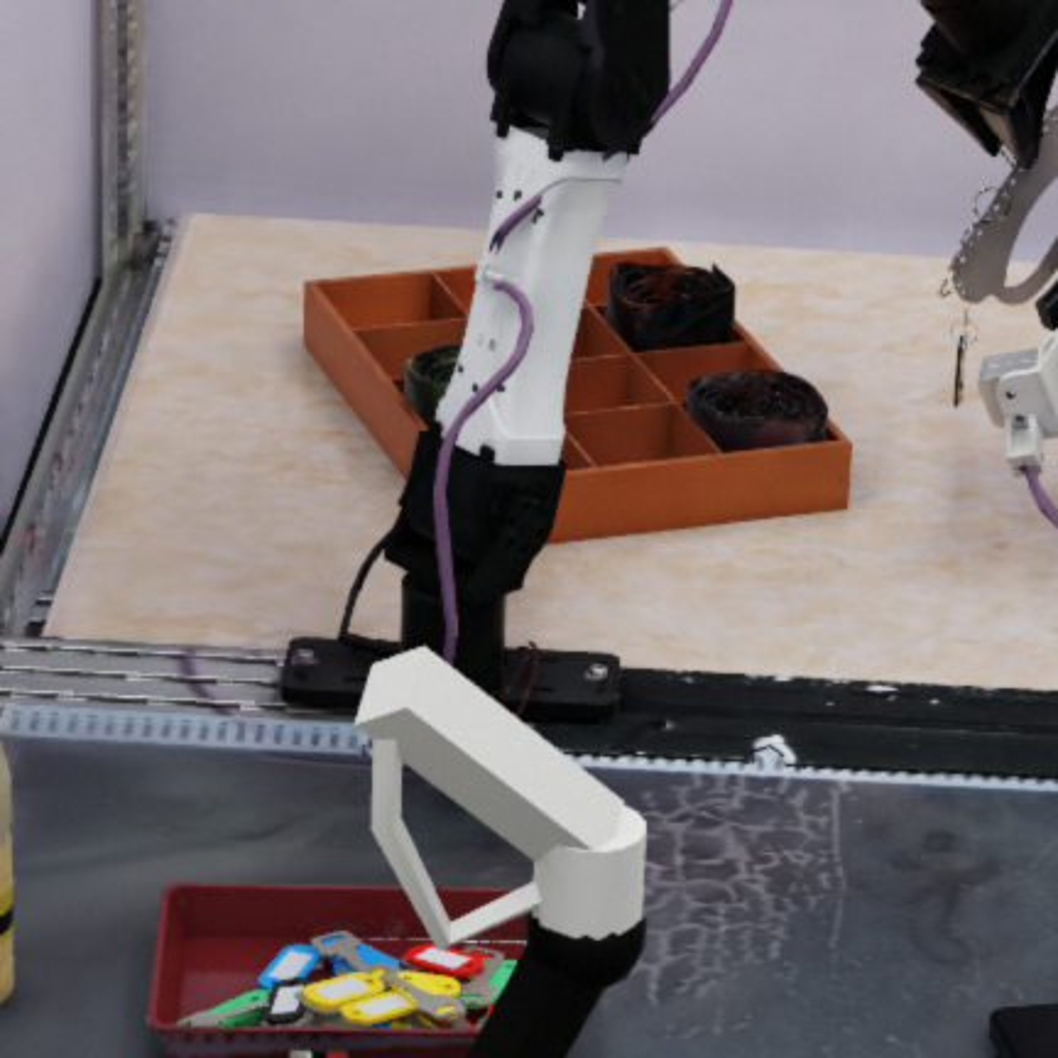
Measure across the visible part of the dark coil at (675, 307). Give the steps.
Actual span ≈ 8.6 cm
Opposite edges: (607, 305), (734, 309)
Apparent span = √((734 − 607)² + (309 − 305)²) = 127 px
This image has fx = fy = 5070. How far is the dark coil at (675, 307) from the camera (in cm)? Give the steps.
Depth = focal length × actual span / apparent span = 5070 × 8.6 / 127 = 343.3 cm
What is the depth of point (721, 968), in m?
2.77
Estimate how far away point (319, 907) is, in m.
2.77
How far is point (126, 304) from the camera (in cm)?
369.0
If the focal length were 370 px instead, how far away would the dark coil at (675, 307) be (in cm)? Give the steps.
Depth = focal length × actual span / apparent span = 370 × 8.6 / 127 = 25.1 cm
